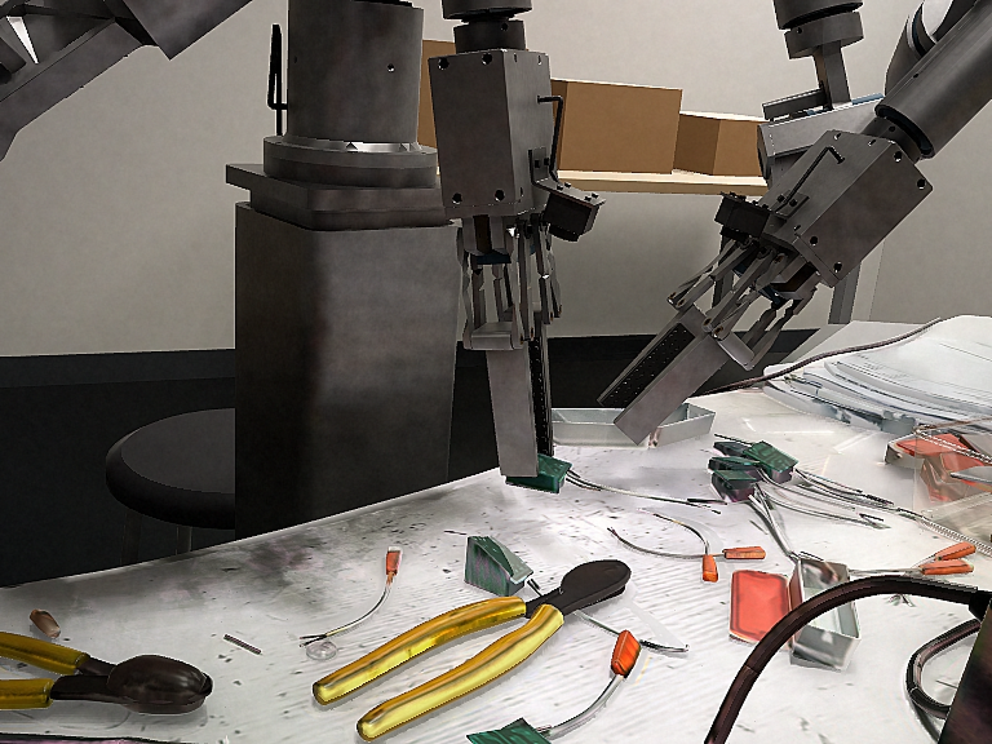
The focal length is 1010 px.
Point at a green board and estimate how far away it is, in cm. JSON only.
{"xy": [549, 482], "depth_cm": 57.5}
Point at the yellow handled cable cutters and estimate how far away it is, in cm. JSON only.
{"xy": [612, 572], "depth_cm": 53.7}
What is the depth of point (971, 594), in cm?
30.5
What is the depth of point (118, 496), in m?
1.28
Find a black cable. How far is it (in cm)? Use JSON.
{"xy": [930, 585], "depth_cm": 31.2}
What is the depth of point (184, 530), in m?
1.55
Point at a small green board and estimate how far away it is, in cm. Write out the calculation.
Position in the image: (508, 572)
Edge pixels: (466, 554), (525, 578)
Span in pixels = √((525 − 466)² + (578 − 554)²) = 64 px
Actual span ≈ 3.4 cm
Depth = focal length × actual span / span in pixels = 1010 × 3.4 / 64 = 53.7 cm
